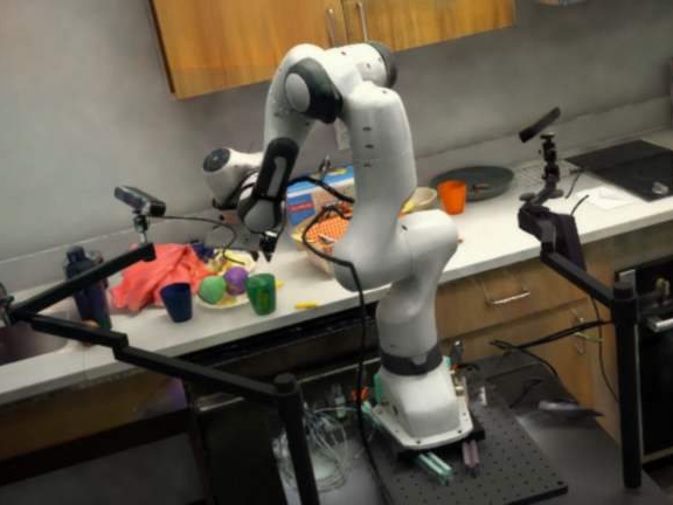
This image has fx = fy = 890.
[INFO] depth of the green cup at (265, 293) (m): 2.09
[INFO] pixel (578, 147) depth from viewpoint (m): 2.90
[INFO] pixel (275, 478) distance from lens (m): 2.23
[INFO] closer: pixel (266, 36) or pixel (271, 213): pixel (271, 213)
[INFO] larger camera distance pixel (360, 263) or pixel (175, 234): pixel (175, 234)
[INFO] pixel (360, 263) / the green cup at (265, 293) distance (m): 0.57
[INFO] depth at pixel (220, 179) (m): 1.86
